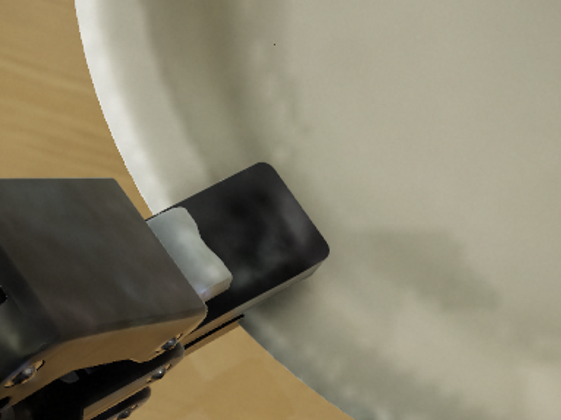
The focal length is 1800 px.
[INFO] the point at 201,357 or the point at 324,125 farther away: the point at 201,357
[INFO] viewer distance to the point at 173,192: 32.8 cm
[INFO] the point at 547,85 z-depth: 37.2 cm
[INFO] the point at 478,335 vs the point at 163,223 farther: the point at 478,335
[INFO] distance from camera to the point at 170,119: 33.3 cm
